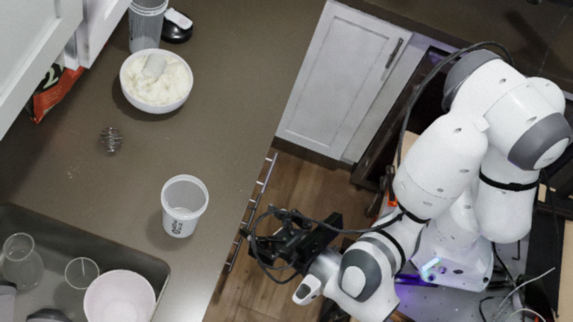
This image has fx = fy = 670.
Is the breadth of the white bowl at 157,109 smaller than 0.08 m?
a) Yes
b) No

b

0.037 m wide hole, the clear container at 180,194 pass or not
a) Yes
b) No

b

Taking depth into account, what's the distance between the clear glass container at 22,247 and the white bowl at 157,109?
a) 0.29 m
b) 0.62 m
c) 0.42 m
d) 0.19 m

c

